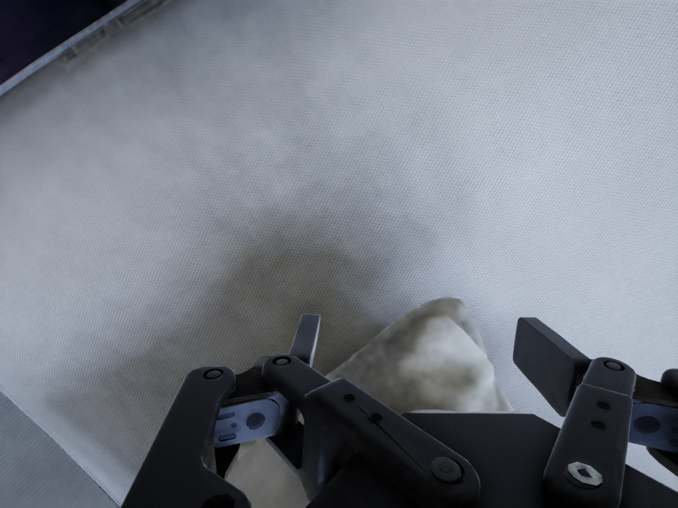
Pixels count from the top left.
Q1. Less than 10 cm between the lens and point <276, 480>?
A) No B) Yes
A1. A)

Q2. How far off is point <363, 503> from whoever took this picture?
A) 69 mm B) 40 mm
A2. A)

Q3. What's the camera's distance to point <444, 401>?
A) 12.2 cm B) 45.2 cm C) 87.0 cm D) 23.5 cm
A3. A)

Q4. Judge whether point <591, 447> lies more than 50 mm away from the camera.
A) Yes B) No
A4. A)

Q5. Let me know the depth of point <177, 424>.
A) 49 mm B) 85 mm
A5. B)

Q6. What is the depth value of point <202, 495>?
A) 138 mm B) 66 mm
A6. B)

